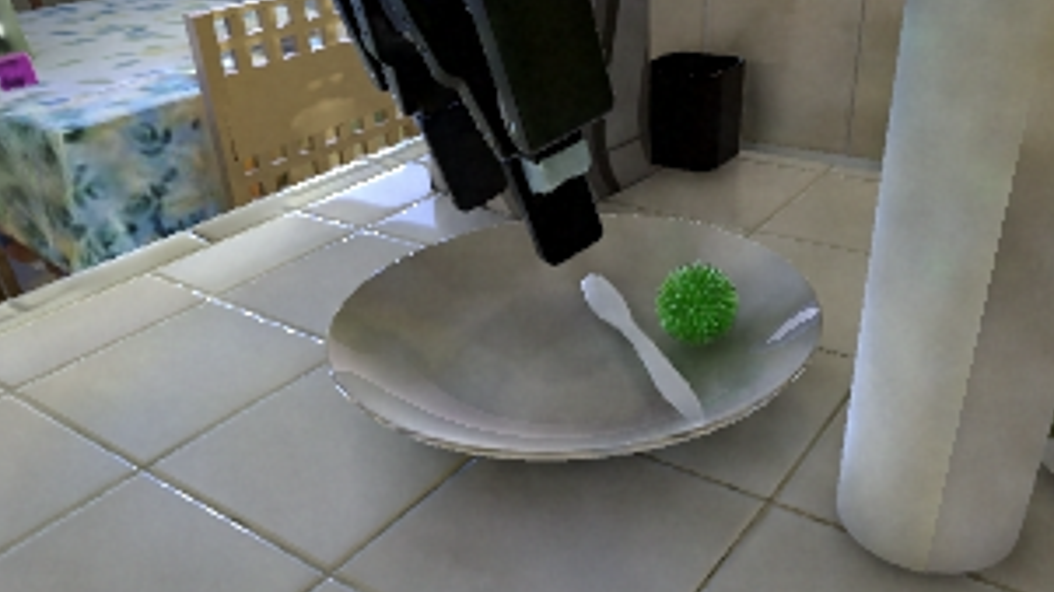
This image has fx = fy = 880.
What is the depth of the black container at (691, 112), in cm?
61.6
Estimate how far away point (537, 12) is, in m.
0.21
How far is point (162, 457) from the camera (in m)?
0.36
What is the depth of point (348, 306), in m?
0.40
